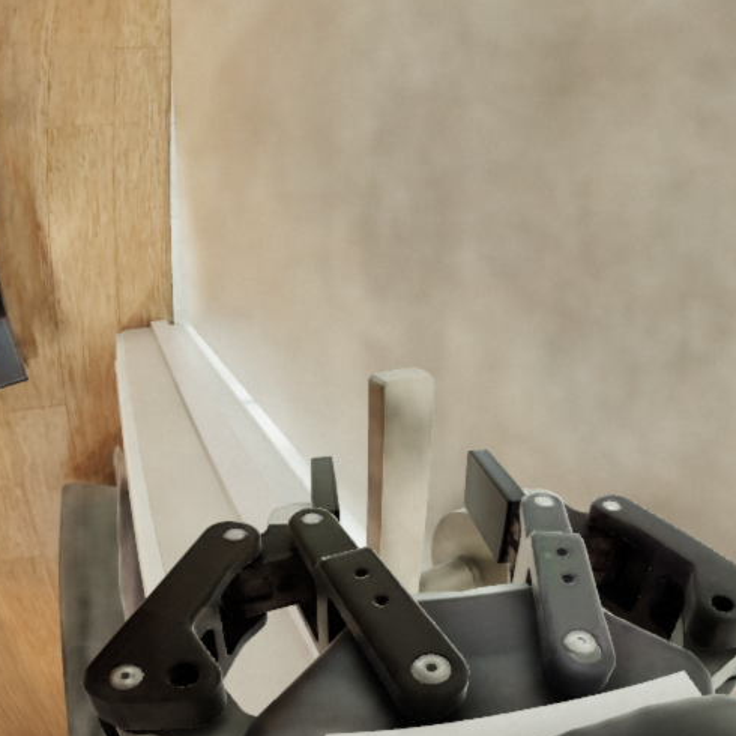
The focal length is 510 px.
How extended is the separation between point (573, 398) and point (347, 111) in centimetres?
22.0

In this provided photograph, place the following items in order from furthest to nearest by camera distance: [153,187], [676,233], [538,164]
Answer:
[153,187], [538,164], [676,233]

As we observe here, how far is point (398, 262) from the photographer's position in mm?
272

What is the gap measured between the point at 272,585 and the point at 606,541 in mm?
85

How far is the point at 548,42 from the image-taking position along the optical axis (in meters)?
0.152

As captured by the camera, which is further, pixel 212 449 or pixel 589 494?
pixel 212 449

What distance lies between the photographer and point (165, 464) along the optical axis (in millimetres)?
442

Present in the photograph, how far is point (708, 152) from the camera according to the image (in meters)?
0.113

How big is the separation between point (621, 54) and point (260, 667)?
311mm

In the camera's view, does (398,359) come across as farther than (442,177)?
Yes

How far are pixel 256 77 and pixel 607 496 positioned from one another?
1.523 ft

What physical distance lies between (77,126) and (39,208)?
182 mm

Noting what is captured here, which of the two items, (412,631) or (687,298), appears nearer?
(412,631)

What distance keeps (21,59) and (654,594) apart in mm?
1172

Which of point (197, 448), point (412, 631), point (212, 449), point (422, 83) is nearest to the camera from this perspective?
point (412, 631)

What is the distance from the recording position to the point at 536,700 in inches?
2.56

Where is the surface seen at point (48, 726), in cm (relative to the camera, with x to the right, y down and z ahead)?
(-100.9, 117.7, 112.2)

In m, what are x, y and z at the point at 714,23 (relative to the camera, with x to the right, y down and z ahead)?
(0.100, -0.096, 0.097)

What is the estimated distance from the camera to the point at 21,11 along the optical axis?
0.674 meters

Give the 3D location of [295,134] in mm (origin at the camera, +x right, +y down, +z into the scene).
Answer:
(-52, -184, 368)

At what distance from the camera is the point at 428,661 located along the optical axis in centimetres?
6.7

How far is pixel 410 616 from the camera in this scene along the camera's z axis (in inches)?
3.05

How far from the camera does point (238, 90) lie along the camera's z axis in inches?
18.97
